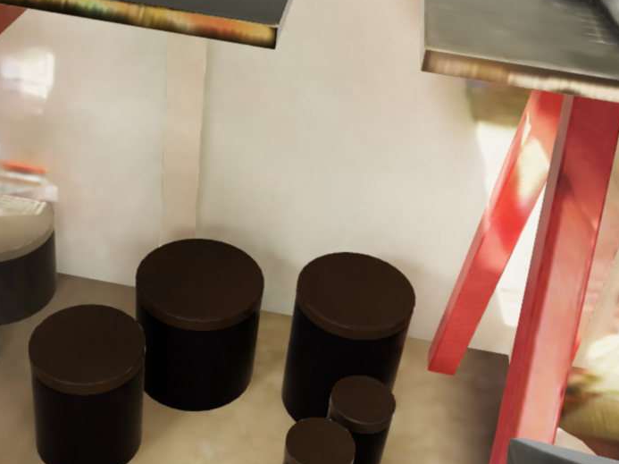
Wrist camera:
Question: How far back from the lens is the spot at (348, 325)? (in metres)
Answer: 1.25 metres

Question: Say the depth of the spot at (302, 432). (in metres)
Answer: 1.14 metres

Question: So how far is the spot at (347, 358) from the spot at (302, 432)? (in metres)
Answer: 0.18 metres

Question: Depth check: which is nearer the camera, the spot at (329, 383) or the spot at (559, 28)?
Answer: The spot at (559, 28)

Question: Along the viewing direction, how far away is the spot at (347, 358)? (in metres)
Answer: 1.29 metres

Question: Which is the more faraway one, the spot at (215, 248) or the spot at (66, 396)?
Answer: The spot at (215, 248)

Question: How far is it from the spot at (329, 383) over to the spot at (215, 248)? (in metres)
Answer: 0.29 metres

